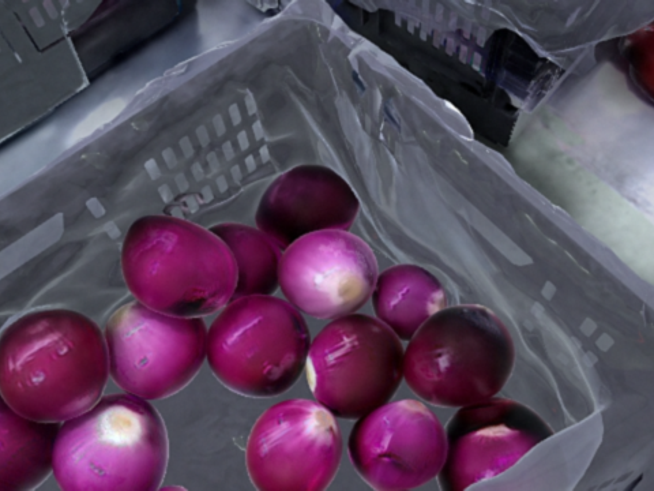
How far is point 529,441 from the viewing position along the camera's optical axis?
0.48 metres

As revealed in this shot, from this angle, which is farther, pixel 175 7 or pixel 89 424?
pixel 175 7

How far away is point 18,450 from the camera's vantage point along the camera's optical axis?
20.25 inches

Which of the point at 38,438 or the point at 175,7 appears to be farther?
the point at 175,7

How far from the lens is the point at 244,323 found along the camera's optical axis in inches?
21.40

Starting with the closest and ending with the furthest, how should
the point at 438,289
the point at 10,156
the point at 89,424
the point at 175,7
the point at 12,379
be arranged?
1. the point at 12,379
2. the point at 89,424
3. the point at 438,289
4. the point at 10,156
5. the point at 175,7

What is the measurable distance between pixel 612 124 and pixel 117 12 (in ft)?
1.74

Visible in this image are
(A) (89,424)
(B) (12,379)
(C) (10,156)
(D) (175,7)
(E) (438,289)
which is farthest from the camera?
(D) (175,7)

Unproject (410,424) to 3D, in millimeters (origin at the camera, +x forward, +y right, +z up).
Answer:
(489, 60, -128)

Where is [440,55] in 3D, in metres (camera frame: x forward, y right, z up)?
(0.654, 0.109, 0.181)

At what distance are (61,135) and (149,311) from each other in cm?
28.8

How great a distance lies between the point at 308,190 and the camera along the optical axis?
58.8 centimetres

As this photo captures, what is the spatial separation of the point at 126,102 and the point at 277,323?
13.77 inches

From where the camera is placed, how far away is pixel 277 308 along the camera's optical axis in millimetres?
549

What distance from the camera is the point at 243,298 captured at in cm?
56.4

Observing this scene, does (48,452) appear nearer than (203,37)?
Yes

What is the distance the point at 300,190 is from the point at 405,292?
12.4 cm

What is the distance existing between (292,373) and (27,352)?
0.19m

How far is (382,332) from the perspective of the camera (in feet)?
1.78

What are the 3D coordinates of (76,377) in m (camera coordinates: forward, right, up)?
(0.499, -0.179, -0.094)

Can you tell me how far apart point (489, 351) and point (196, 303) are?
0.715 ft

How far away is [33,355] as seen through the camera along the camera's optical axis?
48.8 centimetres

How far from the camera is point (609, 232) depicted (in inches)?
25.90
